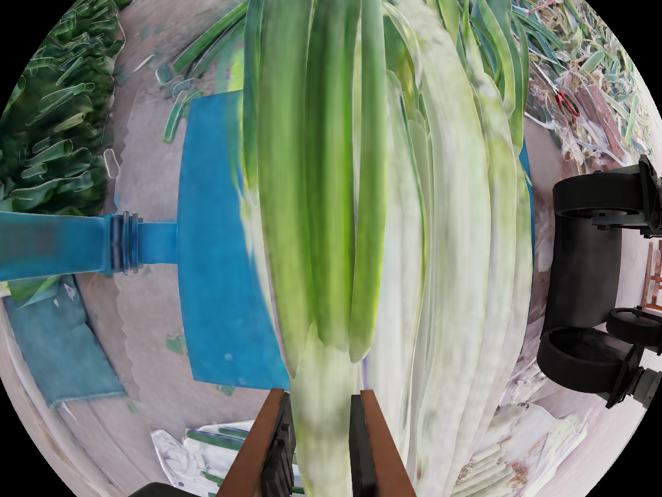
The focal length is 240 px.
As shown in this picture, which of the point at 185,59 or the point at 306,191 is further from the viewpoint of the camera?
the point at 185,59

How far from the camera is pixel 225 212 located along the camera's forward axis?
21.5cm

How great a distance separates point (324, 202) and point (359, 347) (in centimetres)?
4.2

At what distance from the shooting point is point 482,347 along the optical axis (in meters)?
0.12

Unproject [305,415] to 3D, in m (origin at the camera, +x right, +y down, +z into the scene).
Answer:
(-0.008, 0.055, 0.067)

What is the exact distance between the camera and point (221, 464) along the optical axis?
0.34m

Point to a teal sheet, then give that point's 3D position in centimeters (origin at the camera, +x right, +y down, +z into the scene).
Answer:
[73, 350], at (-62.0, 24.5, 31.3)

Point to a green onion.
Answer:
(309, 275)

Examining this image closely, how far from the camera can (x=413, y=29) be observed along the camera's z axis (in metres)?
0.09

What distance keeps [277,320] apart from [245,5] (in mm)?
536

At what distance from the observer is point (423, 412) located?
0.368ft

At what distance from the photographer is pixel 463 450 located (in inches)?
4.79

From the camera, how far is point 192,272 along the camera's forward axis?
0.22 metres

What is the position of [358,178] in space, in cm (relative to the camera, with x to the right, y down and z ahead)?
(1.3, -3.3, 11.3)

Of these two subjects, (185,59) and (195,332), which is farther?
(185,59)

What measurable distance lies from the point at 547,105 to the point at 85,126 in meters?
0.94

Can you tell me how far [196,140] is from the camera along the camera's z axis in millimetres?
211

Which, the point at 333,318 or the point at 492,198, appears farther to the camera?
the point at 492,198

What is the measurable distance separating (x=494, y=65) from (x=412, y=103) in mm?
87
